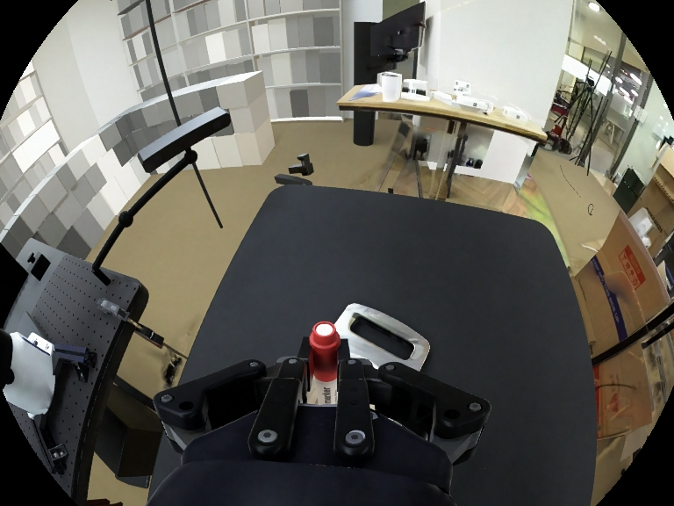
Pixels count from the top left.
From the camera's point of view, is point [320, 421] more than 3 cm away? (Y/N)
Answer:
Y.
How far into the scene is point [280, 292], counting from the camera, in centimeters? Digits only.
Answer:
37.9
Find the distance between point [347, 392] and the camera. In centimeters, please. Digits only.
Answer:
8.3
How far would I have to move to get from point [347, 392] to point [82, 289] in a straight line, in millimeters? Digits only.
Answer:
669
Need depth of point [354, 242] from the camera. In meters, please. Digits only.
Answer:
0.441
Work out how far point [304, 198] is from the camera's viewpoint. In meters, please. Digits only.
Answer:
0.521
